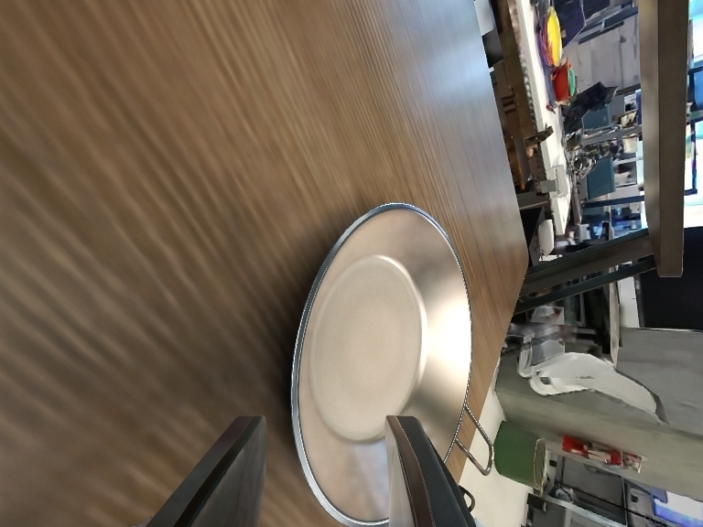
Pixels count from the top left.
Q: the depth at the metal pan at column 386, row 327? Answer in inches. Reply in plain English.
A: By my estimate, the metal pan at column 386, row 327 is 6.2 in from the camera.
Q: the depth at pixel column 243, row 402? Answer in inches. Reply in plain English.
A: By my estimate, pixel column 243, row 402 is 4.0 in from the camera.
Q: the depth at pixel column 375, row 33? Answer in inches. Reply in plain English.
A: By my estimate, pixel column 375, row 33 is 6.5 in from the camera.
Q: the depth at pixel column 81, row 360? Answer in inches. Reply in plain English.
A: By my estimate, pixel column 81, row 360 is 2.8 in from the camera.
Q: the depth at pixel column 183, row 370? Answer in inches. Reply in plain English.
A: By my estimate, pixel column 183, row 370 is 3.5 in from the camera.
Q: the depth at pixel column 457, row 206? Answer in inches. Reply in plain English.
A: By my estimate, pixel column 457, row 206 is 9.2 in from the camera.
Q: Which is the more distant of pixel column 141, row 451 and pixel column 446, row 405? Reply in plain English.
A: Of pixel column 141, row 451 and pixel column 446, row 405, the one farther from the camera is pixel column 446, row 405.
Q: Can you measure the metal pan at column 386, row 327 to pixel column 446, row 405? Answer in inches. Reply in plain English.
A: From the metal pan at column 386, row 327 to pixel column 446, row 405 it is 2.4 in.
